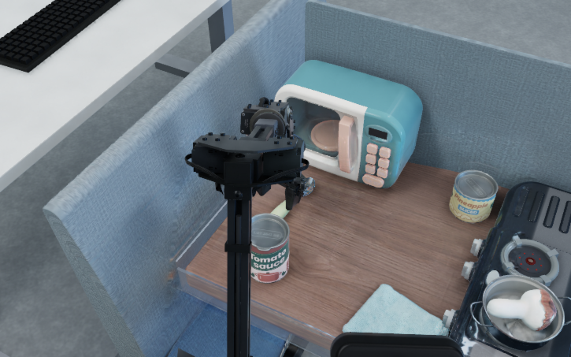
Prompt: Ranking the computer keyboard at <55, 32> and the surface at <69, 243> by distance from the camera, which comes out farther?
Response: I think the computer keyboard at <55, 32>.

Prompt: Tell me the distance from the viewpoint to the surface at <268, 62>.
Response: I'd say 1172 mm.

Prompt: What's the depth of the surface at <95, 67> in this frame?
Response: I'd say 1257 mm.

